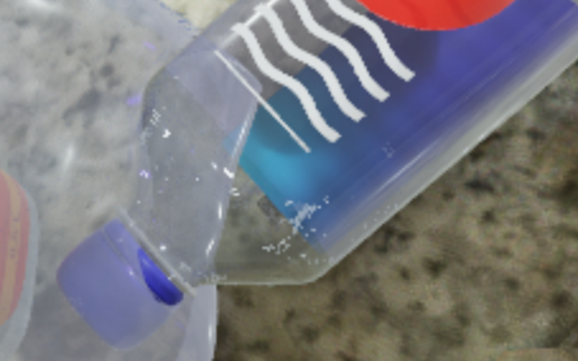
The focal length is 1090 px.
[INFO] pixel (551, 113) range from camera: 31.6 centimetres
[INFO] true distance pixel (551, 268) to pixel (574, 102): 4.8 centimetres
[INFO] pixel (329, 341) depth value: 30.7 centimetres
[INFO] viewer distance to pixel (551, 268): 30.4 centimetres
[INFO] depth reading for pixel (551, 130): 31.5 centimetres
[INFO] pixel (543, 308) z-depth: 30.1 centimetres
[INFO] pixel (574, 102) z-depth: 31.6 centimetres
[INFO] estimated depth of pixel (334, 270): 31.2 centimetres
